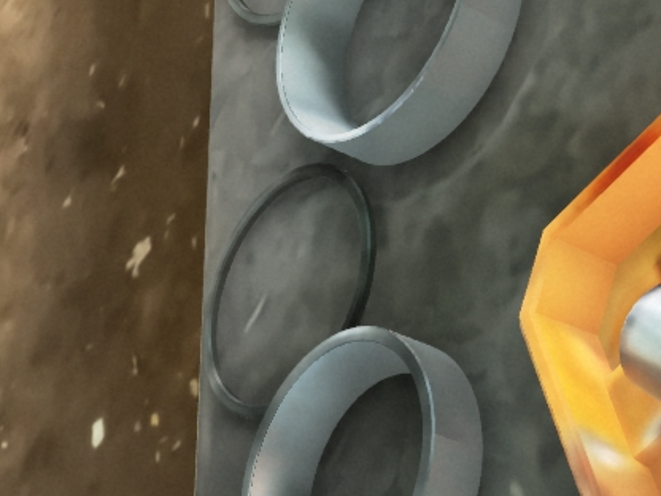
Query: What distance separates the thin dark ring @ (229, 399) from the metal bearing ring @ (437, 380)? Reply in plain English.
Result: Roughly 10.2 cm.
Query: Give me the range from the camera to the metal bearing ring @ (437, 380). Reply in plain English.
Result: It's about 54.6 cm away.
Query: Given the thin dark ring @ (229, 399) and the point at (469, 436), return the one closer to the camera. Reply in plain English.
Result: The nearer one is the point at (469, 436).
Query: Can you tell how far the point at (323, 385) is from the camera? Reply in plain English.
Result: I'd estimate 58.8 cm.
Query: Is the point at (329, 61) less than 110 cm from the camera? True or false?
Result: True.
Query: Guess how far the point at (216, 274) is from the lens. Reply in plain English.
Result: The point at (216, 274) sits about 65.8 cm away.
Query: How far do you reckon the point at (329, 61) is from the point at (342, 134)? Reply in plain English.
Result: Close to 4.9 cm.
